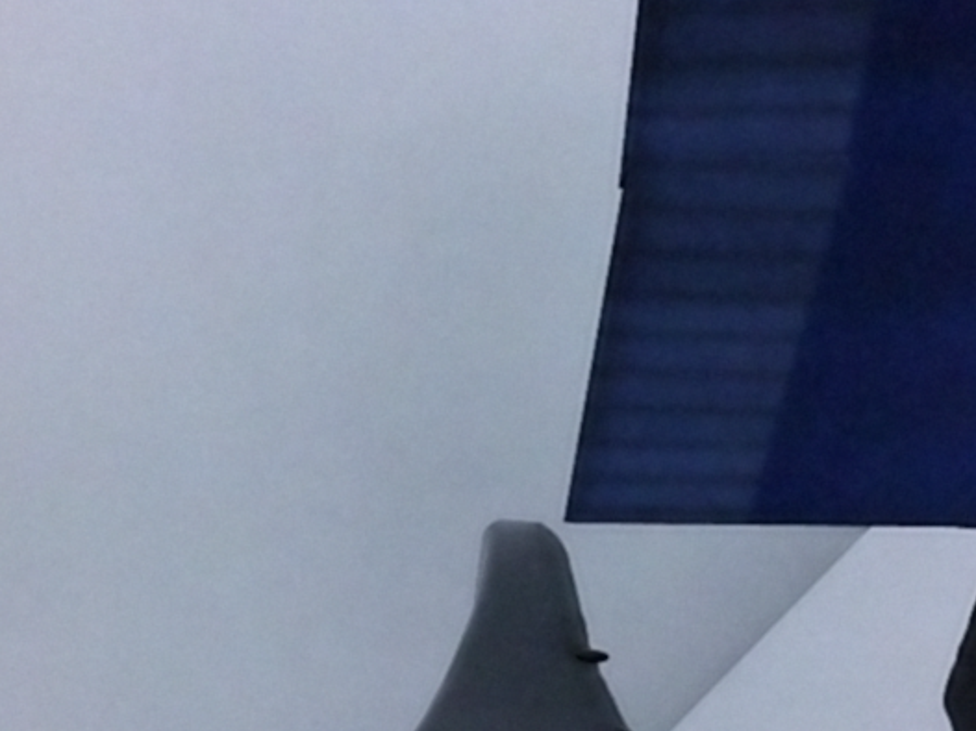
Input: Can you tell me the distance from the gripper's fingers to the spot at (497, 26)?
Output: 39 centimeters
